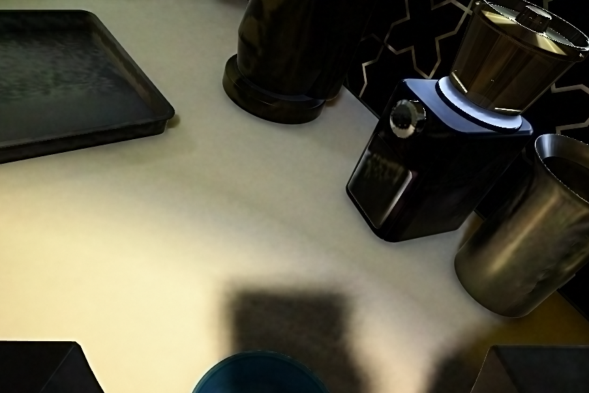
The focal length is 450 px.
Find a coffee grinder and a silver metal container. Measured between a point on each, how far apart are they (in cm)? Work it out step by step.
Coffee grinder: pixel (408, 149), depth ≈ 48.6 cm
Silver metal container: pixel (512, 248), depth ≈ 47.2 cm
Gap across the image ≈ 14.9 cm
Depth gap = 48.6 − 47.2 = 1.4 cm
Distance = √(gap across the image² + depth gap²) = √(14.9² + 1.4²) = 15.0 cm
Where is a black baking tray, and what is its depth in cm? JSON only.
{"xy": [5, 71], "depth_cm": 56.6}
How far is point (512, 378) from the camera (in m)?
0.044
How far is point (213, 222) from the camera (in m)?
0.493
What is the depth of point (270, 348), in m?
0.405
